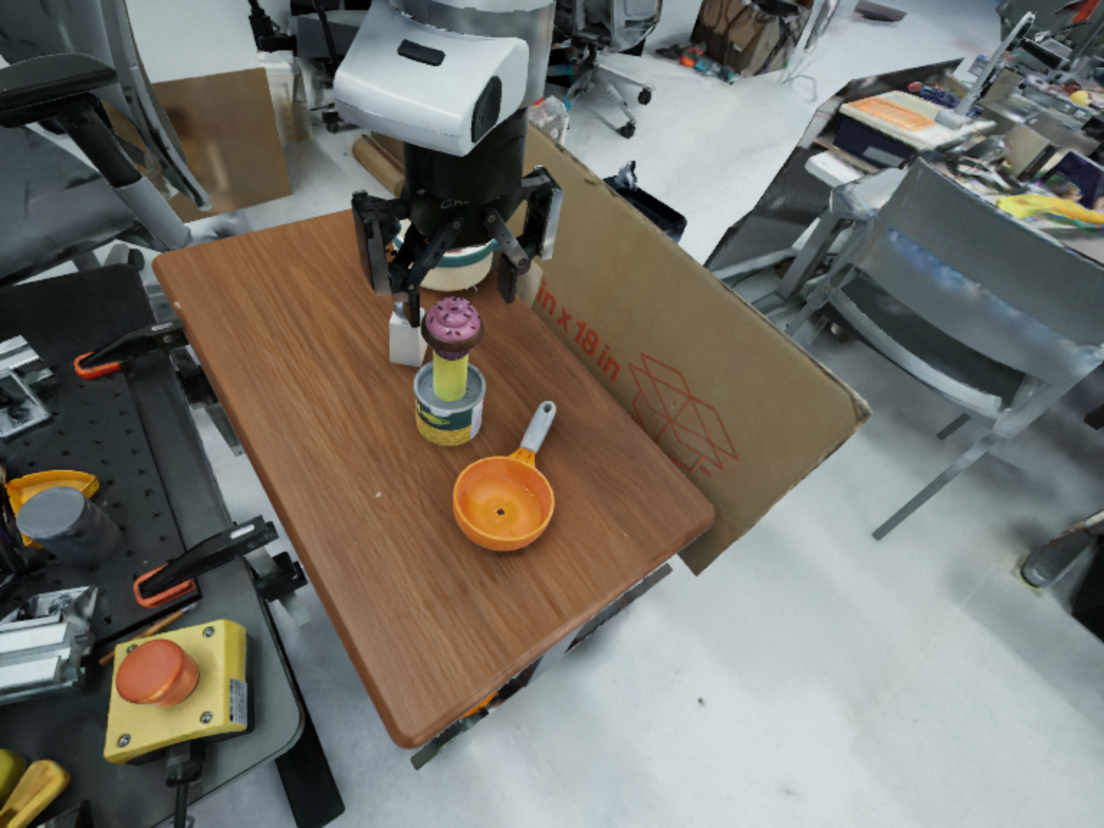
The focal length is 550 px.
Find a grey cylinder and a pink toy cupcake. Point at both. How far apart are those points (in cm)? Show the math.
Grey cylinder: pixel (76, 522), depth: about 41.8 cm
Pink toy cupcake: pixel (442, 321), depth: about 43.0 cm
Offset in the image plane: about 31.5 cm
Depth offset = 43.0 - 41.8 = 1.2 cm
Total distance = sqrt(offset in the image plane^2 + depth offset^2) = sqrt(31.5^2 + 1.2^2) = 31.5 cm
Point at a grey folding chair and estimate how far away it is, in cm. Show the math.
Position in the image: (940, 322)
Opposite edges: (829, 194), (1015, 435)
Size in the image = sqrt((1015 - 829)^2 + (435 - 194)^2) = 304 px
True size: about 61.4 cm
Distance from the camera = focal length * true size / size in the image = 550 * 61.4 / 304 = 111.1 cm
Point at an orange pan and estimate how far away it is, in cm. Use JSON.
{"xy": [511, 509], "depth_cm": 50.6}
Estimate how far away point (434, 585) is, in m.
0.459
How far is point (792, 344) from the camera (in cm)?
46.9
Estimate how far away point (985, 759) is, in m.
1.178
